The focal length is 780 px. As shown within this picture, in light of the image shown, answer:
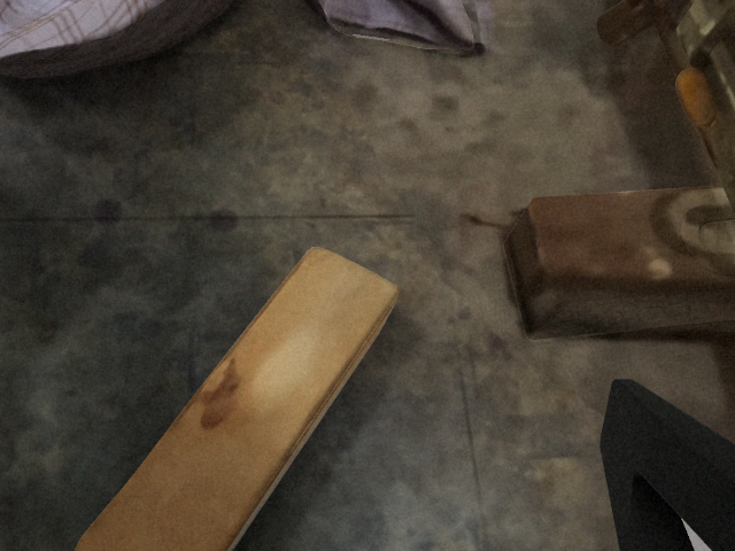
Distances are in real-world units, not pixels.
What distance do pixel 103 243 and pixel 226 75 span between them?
14.6 centimetres

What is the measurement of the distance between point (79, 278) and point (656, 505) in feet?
1.291

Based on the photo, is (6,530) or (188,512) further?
(6,530)

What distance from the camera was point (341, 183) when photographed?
498 millimetres

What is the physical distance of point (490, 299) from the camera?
477 millimetres

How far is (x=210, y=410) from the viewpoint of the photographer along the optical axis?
0.359m

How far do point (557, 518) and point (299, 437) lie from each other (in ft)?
0.527

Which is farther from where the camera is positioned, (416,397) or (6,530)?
(416,397)

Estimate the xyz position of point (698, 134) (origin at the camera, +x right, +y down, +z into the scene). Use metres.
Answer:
(0.238, -0.101, 0.559)

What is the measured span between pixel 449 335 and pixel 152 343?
0.171 meters

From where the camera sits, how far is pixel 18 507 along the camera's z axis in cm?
38.8

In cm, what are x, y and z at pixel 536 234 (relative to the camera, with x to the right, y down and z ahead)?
(9.6, -2.3, 43.9)

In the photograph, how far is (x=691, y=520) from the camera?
0.303 ft

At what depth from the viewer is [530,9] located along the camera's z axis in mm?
589

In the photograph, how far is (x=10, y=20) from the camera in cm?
41.2

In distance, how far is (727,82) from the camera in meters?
0.423

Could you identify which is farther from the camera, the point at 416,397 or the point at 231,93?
the point at 231,93

